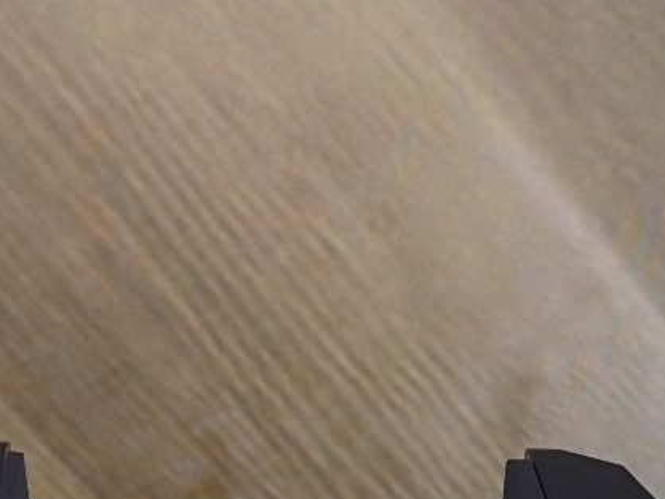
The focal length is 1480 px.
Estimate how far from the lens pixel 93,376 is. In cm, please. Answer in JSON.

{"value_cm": 31.8}

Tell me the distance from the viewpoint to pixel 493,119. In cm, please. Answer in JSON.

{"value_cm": 31.7}

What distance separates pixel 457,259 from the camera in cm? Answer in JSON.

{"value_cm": 32.3}

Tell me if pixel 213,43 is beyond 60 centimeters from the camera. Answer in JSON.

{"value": false}

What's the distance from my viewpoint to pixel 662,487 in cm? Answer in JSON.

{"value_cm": 34.2}

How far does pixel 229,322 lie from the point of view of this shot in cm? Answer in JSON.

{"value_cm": 32.0}

